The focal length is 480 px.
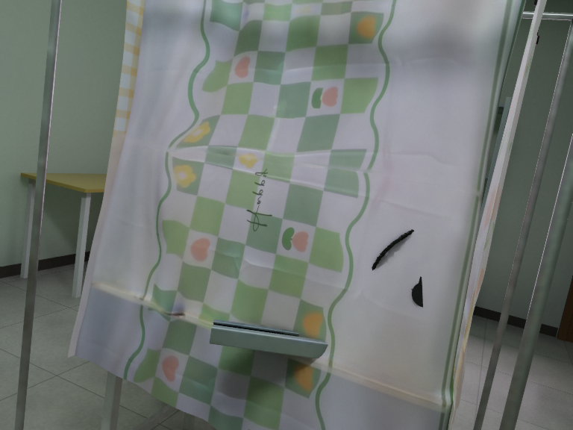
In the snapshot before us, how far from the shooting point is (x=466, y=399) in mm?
2673

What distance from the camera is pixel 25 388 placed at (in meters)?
1.406

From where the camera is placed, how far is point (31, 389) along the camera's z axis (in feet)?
6.894

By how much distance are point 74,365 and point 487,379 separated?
186.9 cm

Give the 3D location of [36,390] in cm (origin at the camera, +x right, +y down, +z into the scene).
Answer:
(-108.9, 76.4, 210.2)

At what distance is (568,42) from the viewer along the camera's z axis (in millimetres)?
1483

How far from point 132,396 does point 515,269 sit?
5.537 feet

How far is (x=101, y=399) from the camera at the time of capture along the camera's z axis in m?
2.114

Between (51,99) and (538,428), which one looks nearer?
(51,99)

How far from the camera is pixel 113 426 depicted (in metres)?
1.532

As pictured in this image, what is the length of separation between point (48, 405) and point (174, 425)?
20.87 inches

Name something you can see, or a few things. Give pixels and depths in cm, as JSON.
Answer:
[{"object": "metal rail", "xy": [260, 342], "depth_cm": 113.2}]

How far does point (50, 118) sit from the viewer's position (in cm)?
129.3

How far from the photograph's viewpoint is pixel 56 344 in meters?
2.529

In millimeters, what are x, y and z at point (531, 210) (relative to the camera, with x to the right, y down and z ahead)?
(792, -16, 1556)

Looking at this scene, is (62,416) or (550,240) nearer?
(550,240)

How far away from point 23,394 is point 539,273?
1.398 metres

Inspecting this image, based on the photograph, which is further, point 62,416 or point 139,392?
point 139,392
